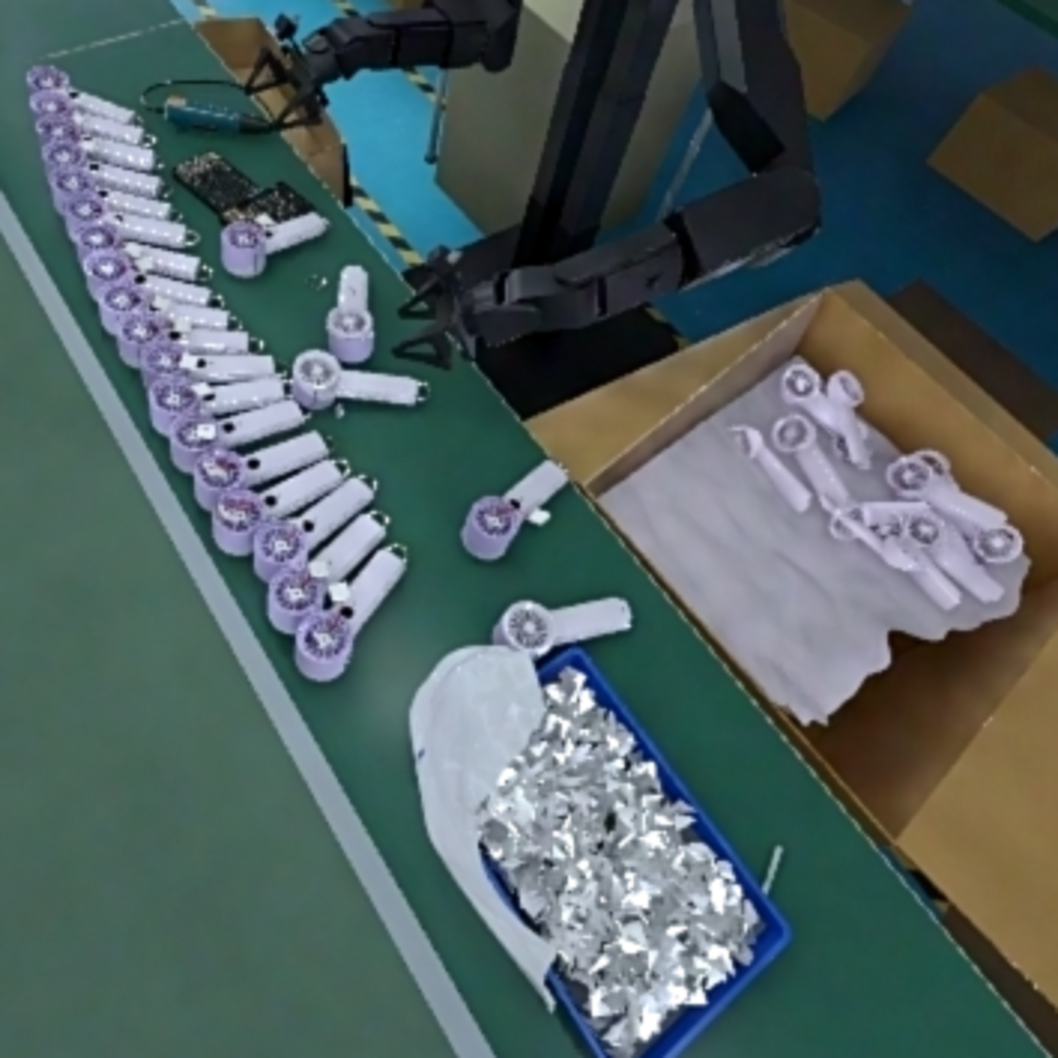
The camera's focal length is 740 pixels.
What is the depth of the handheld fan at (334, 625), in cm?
90.8
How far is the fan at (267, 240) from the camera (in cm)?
122.5
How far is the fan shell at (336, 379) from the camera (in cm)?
105.2
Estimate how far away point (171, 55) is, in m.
1.42
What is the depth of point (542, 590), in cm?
95.1
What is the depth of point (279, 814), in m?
0.79
